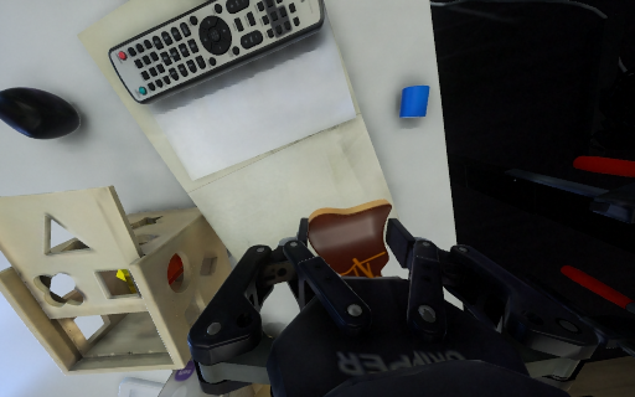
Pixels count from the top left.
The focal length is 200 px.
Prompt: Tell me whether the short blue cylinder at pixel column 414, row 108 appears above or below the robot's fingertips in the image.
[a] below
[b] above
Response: [b] above

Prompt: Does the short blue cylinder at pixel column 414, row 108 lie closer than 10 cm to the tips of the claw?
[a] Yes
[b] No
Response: [b] No

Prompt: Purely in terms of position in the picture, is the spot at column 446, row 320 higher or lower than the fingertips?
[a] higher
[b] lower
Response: [b] lower

